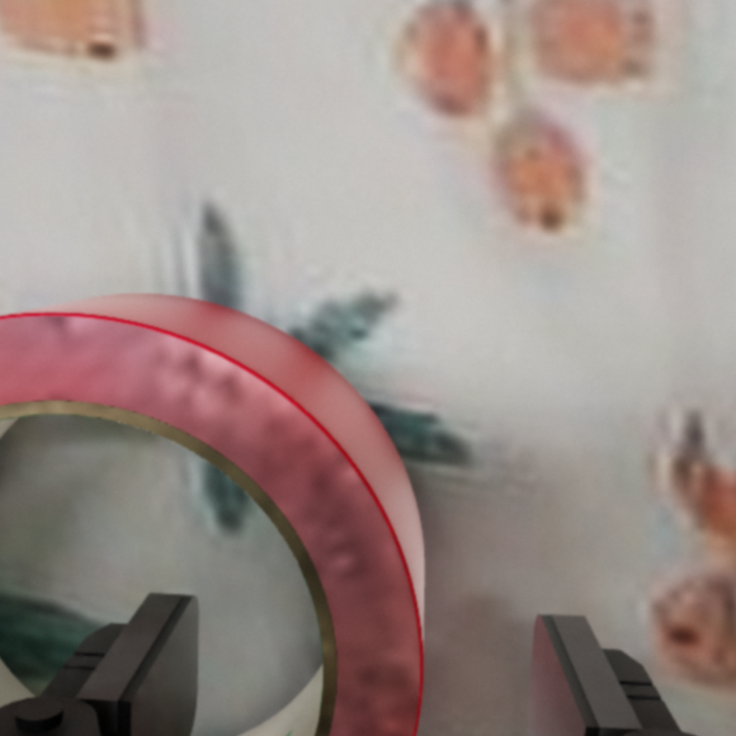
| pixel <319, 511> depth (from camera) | 13.8 cm |
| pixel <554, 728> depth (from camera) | 13.1 cm |
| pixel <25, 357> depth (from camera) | 13.7 cm |
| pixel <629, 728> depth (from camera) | 11.3 cm |
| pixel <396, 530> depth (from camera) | 14.1 cm |
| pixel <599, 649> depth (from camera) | 13.4 cm |
